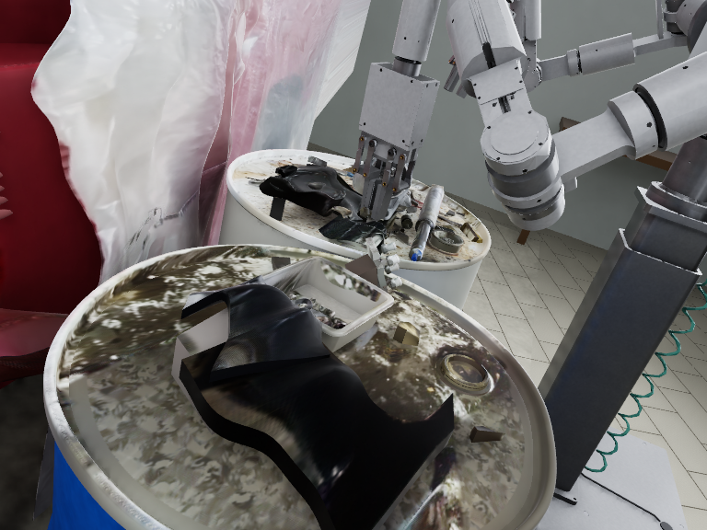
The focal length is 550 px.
Q1. What distance separates the gray pump flange near <360, 266> from the black curved panel near <306, 394>?
1. 33 cm 2. 57 cm
A1. 1

Q2. What distance separates the large bung plug near <478, 376> from the silver shock absorber near <428, 210>?
1. 52 cm 2. 36 cm
A2. 1

Q3. What distance separates the spot at pixel <316, 497> from the spot at pixel <601, 350>?
1. 572 cm 2. 299 cm 3. 82 cm 4. 156 cm
A3. 3

Q4. What distance separates the spot at pixel <270, 227> from the spot at pixel <528, 466>?
1. 88 cm 2. 60 cm 3. 130 cm
A4. 2

